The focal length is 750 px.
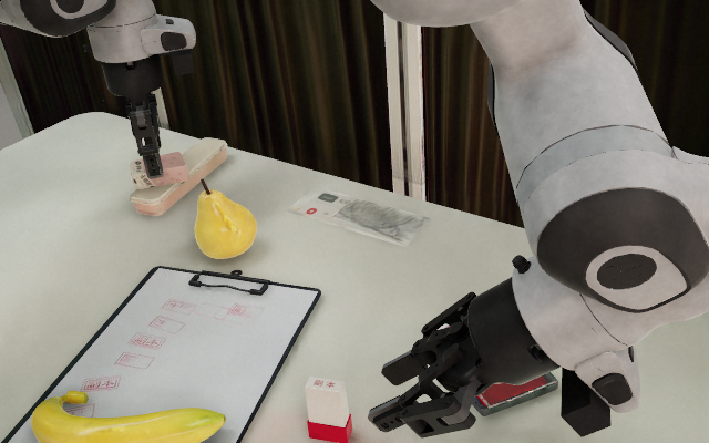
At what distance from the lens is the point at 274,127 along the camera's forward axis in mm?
1270

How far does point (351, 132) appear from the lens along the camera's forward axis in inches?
47.73

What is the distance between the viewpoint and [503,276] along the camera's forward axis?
866mm

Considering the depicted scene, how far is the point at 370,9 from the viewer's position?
3.640ft

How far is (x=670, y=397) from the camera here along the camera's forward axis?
27.30 inches

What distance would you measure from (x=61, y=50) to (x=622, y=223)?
140.2 cm

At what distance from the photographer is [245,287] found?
87.1cm

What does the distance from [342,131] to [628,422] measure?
691mm

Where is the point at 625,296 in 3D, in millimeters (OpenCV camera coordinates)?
(158, 44, 436)

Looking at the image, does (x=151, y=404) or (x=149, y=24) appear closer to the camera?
(x=151, y=404)

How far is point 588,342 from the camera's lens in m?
0.504

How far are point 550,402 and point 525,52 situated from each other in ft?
1.229

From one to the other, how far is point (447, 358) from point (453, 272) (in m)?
0.311

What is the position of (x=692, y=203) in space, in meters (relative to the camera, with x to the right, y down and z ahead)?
(0.187, -0.010, 0.412)

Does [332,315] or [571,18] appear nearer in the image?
[571,18]

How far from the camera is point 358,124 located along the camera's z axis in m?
1.206

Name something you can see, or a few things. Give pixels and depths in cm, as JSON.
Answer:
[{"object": "stamp", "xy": [326, 420], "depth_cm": 66.5}, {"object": "long case", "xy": [203, 174], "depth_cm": 111.1}, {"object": "yellow pear", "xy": [236, 228], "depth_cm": 90.5}]

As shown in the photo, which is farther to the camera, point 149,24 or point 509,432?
point 149,24
